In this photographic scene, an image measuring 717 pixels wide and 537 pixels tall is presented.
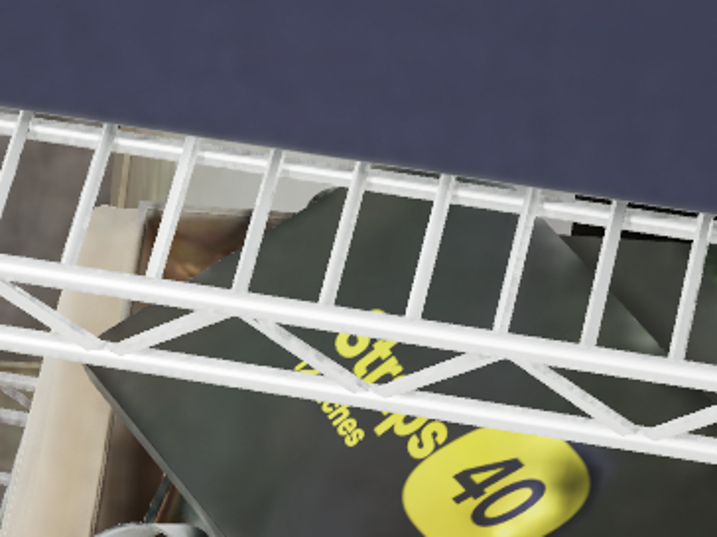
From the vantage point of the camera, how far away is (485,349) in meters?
1.094

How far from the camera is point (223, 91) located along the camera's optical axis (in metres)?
1.109

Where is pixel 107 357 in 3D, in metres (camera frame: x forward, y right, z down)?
(1.128, -0.058, 0.020)

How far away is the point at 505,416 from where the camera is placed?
1115 mm

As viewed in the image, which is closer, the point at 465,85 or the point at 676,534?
the point at 465,85

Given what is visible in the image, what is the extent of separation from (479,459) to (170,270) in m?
0.216

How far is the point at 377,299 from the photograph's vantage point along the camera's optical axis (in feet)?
5.928

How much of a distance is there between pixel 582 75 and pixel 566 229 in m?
1.869

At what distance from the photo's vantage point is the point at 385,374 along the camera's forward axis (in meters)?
1.787

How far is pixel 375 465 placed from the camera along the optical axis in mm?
1765

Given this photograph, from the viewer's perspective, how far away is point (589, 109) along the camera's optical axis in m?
1.087

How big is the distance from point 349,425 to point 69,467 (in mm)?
122

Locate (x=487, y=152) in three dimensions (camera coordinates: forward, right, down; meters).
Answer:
(1.107, 0.029, -0.026)

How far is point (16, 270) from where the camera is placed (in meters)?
1.109

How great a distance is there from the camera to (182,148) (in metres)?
1.140

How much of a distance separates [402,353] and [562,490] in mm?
89

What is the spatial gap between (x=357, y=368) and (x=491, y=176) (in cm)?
67.9

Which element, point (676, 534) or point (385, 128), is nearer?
point (385, 128)

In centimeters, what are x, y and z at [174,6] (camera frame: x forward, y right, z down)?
(108.9, -4.1, -5.8)

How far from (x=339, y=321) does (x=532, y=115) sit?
6.3cm
